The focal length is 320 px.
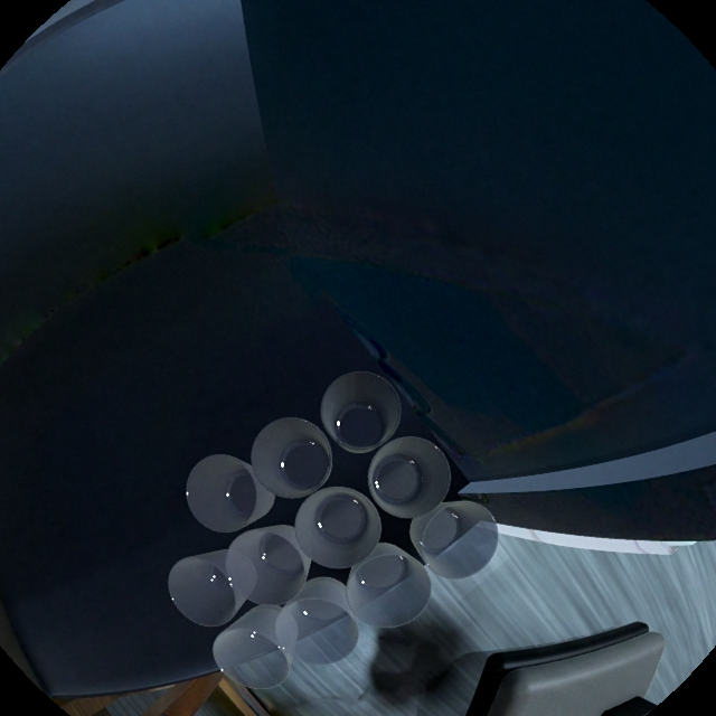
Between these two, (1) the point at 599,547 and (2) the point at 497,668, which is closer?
(1) the point at 599,547

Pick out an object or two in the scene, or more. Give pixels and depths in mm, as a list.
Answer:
- glass [228,490]: 222 mm

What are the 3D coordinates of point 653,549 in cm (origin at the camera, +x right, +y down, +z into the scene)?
(13.3, 8.6, 7.8)

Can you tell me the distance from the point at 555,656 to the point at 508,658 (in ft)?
0.379

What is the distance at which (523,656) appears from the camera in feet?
1.212

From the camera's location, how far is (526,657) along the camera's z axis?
364 millimetres

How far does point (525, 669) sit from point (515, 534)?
0.487 m

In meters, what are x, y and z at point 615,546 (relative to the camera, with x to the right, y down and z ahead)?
(0.132, 0.096, 0.103)

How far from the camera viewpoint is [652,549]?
7.9cm

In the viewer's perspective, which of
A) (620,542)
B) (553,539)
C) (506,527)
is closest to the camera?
(620,542)

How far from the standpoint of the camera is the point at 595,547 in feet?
0.394

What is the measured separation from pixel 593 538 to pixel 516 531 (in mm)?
98

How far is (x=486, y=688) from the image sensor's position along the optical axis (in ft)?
1.116

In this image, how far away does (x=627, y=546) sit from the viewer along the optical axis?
95 mm

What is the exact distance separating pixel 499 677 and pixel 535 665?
8.1 cm

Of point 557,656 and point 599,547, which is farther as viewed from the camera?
point 557,656

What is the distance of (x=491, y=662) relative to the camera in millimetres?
378

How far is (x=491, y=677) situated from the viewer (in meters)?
0.350
